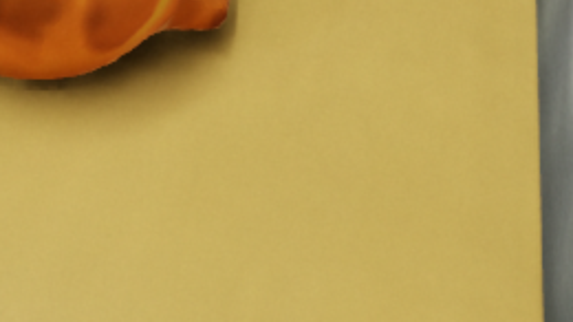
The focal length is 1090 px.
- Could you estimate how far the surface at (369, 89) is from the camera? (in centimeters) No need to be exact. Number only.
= 15
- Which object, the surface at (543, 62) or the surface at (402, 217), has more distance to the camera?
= surface at (543, 62)
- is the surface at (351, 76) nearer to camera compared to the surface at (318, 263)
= Nope
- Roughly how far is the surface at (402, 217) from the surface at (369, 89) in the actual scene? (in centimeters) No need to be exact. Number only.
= 2
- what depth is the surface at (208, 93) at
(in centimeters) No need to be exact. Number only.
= 14
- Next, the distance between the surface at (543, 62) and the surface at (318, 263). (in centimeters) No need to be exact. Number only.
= 11
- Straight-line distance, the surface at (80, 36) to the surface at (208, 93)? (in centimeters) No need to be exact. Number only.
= 2
